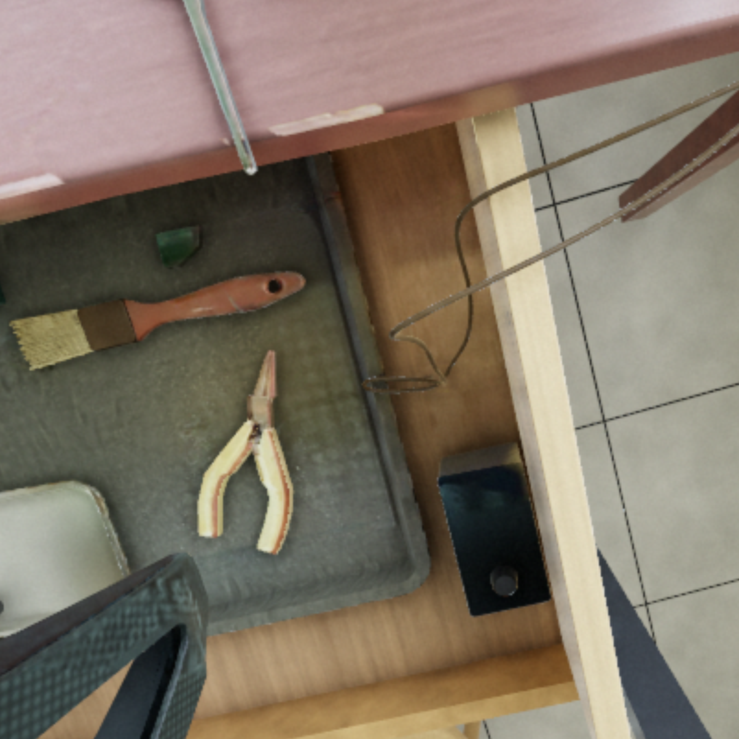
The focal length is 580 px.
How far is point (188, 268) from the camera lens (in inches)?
15.25

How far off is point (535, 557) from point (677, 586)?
3.159 feet

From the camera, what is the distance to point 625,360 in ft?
3.388

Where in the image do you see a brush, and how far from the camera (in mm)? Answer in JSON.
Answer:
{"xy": [46, 332], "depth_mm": 396}

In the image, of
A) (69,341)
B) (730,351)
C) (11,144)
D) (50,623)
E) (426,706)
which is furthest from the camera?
(730,351)

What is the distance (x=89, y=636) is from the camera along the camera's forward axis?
3.00 inches

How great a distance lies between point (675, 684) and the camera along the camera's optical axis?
0.378 m

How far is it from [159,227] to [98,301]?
58 mm

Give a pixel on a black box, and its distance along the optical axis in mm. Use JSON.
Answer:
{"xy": [489, 570], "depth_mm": 313}

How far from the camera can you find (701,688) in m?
1.032

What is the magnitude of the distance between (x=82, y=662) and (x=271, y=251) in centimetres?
32.0

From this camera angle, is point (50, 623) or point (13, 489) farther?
point (13, 489)

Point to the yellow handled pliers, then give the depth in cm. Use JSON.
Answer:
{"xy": [262, 437], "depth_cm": 37.7}

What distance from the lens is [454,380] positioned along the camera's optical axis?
14.38 inches

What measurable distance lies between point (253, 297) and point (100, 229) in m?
0.096

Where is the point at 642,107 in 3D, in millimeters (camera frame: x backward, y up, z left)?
(-1010, 434, -478)

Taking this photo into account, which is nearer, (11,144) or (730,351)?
(11,144)

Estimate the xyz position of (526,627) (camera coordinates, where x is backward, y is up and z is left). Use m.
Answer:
(-0.365, -0.181, -0.110)

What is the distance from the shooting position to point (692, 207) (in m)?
1.000

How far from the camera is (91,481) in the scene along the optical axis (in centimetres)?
40.8
